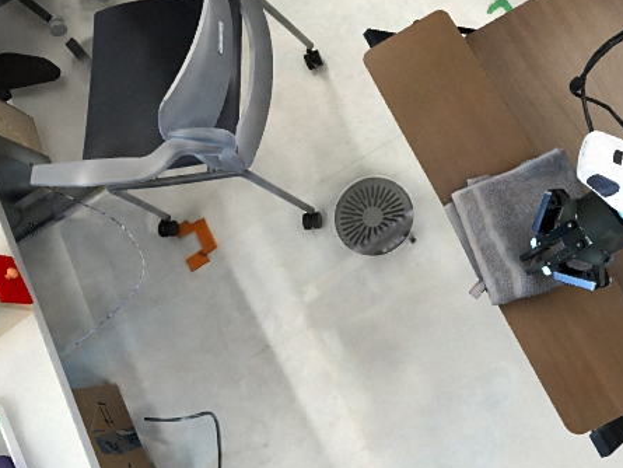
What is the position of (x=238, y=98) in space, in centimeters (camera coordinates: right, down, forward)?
(-16.8, -31.4, 146.6)

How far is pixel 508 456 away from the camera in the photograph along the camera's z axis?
1576 millimetres

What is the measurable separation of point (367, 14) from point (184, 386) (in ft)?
4.078

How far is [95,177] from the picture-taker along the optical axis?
1288 millimetres

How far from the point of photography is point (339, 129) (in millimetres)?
1881

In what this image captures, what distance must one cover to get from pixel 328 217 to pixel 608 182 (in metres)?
1.242

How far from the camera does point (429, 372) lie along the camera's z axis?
1.672m

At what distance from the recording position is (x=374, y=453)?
1.677 meters

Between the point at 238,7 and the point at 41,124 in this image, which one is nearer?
the point at 238,7

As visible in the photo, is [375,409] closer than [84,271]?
Yes

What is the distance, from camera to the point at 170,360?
190.5 centimetres

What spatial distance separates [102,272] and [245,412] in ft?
2.114

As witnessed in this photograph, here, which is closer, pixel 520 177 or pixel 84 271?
pixel 520 177

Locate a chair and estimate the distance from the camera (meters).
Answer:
(175, 98), 1.175 meters

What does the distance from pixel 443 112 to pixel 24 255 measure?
65.96 inches

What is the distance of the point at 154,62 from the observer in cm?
154.1

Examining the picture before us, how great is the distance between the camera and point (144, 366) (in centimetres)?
192.6

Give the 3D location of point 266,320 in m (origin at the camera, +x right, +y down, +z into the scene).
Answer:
(-0.127, 0.246, 1.837)
